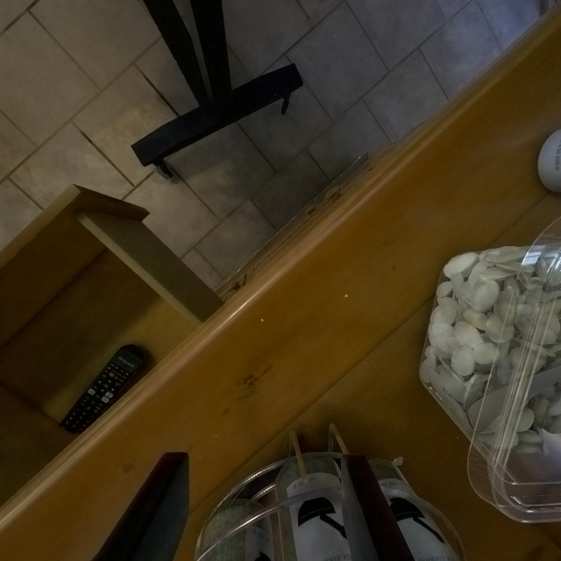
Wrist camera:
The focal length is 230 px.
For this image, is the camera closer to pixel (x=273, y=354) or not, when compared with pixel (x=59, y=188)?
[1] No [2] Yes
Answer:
2
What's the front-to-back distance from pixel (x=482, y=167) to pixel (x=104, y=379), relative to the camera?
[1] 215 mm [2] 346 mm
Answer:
1
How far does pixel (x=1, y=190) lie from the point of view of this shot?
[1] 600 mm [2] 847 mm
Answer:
2
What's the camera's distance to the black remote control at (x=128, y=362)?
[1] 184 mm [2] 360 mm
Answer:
2
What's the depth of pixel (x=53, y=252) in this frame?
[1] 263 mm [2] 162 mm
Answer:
1
